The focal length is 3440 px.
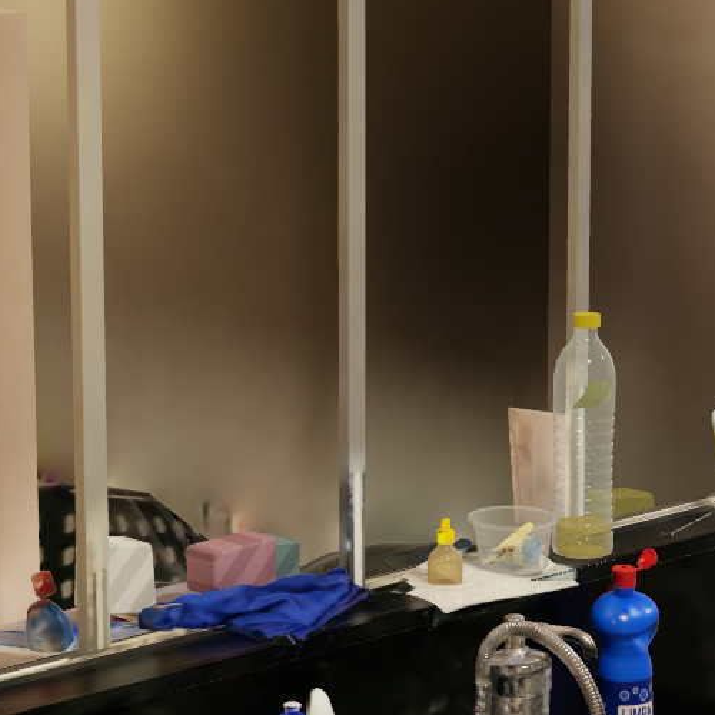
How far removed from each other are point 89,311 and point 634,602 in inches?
30.01

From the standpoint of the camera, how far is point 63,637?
11.947 feet

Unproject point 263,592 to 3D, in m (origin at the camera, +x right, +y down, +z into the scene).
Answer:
(-0.100, 0.252, 3.681)

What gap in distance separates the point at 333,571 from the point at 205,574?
0.142m

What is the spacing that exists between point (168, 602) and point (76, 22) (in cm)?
64.2

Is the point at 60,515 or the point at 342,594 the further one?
the point at 60,515

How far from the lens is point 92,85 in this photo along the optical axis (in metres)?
3.449

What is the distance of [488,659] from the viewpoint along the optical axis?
3641mm

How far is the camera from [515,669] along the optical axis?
364.6cm

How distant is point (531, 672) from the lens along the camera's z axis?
365.0cm

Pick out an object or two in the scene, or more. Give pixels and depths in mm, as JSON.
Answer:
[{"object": "chrome tap", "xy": [524, 698], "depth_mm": 3655}, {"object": "blue cloth", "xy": [302, 614], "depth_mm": 3649}, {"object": "clear plastic tub", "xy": [516, 529], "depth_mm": 3808}]

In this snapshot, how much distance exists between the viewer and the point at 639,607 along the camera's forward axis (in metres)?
3.858

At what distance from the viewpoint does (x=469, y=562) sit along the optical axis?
3.872 metres

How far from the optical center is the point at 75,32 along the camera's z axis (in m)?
3.428

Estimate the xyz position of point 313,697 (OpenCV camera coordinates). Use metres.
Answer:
(-0.046, 0.359, 3.627)

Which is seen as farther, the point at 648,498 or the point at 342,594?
the point at 648,498

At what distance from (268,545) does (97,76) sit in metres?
0.597

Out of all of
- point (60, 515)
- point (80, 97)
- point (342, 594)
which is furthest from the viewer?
point (60, 515)
